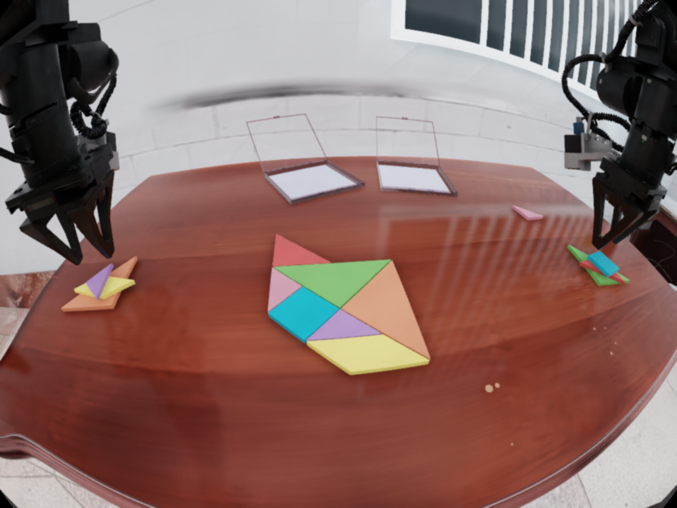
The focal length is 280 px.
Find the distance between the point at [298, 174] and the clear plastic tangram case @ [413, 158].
Looks like 209 mm.
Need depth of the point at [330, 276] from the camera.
It's roughly 238 mm from the lens.
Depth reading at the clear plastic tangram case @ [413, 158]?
The clear plastic tangram case @ [413, 158] sits about 481 mm away.
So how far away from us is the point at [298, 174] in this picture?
About 434 mm from the camera.
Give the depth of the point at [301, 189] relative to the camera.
Estimated at 386 mm.
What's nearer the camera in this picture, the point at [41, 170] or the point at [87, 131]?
The nearer one is the point at [41, 170].
